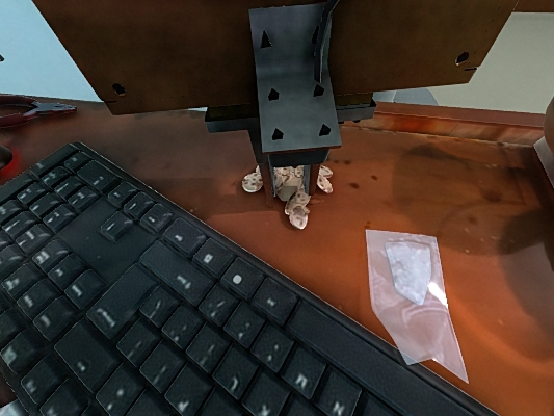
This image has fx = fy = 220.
Compare the spotted oval disc located at 297,202 with the red handled pliers located at 56,108: which one is closer to the camera? The spotted oval disc.
Depth difference? the spot at pixel 41,263 vs. the spot at pixel 249,319. 0.022 meters.
What's the distance between the red handled pliers located at 56,108 and the spot at pixel 249,319? 0.306 meters.
please estimate depth for the spot at pixel 264,343 0.118 meters.
How far is the spot at pixel 127,207 away from the spot at pixel 215,242? 0.075 meters.
What depth does the camera see the spot at pixel 127,207 at? 0.165 meters.
